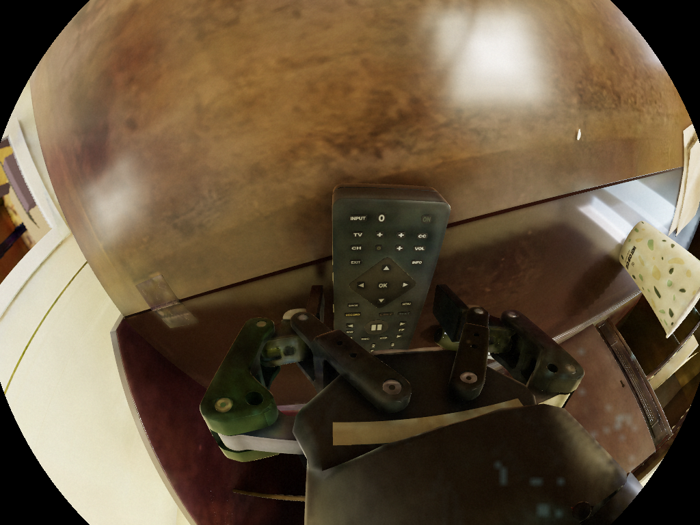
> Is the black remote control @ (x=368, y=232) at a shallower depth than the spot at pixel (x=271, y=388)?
Yes
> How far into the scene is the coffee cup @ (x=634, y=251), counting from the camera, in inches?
5.7 inches
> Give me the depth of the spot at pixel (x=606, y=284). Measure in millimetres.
201 millimetres
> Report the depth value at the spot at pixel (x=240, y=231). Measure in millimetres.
147 millimetres
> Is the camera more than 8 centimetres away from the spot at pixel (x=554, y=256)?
Yes
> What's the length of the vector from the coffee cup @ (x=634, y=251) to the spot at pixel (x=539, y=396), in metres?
0.247 metres
